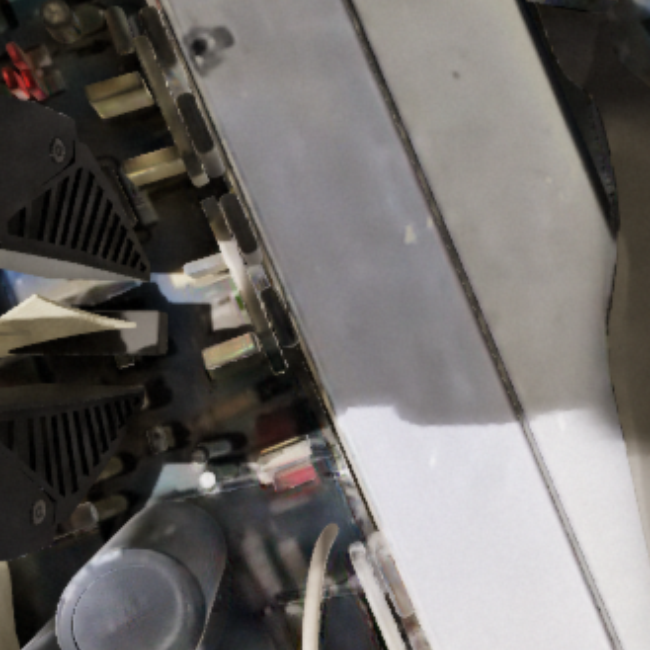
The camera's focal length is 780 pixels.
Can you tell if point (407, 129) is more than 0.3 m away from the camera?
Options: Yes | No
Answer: No
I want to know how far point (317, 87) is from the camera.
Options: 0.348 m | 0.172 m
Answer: 0.172 m
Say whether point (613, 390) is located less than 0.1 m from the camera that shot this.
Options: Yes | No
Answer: No
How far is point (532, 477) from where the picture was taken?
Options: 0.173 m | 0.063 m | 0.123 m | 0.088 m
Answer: 0.173 m
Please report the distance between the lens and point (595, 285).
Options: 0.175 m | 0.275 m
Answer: 0.175 m
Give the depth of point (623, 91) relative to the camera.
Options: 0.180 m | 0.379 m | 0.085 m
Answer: 0.180 m
